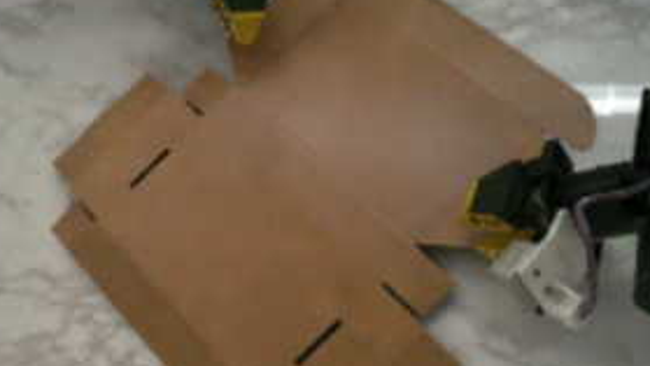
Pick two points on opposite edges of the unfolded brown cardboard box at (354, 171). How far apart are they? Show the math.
Physical span ~ 46.2 cm
Edge pixels: (163, 363), (493, 33)
Apparent span = sqrt((493 - 163)**2 + (363 - 33)**2) = 467 px
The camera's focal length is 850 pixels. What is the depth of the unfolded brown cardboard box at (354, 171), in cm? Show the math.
Distance = focal length * physical span / apparent span = 850 * 46.2 / 467 = 84.1 cm
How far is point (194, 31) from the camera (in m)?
0.971
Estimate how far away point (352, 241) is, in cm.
80.2
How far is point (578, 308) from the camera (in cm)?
63.0
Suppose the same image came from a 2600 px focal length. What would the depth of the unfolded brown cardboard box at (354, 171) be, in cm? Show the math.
Distance = focal length * physical span / apparent span = 2600 * 46.2 / 467 = 257.2 cm
